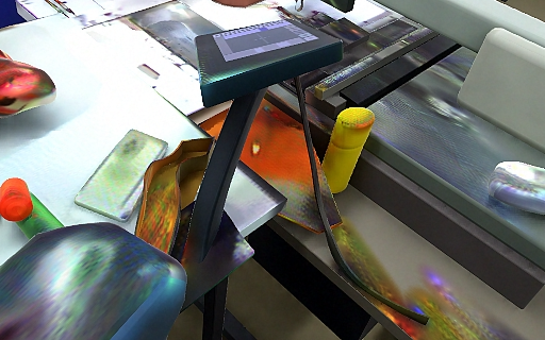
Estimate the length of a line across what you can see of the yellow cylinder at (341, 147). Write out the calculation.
Real size ≈ 6.7 cm
Edge pixels: (329, 142), (359, 154)
Apparent size = √((359 - 329)² + (154 - 142)²) = 32 px
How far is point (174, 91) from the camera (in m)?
1.055
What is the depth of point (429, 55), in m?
1.216
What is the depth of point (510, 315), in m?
0.875
